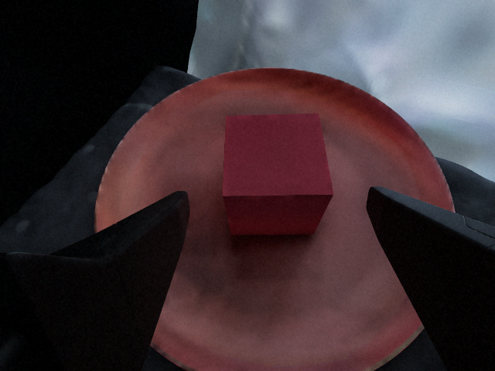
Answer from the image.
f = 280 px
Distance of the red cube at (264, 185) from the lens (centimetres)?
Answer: Looks like 12.7cm.
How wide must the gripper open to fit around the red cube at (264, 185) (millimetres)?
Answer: 50mm
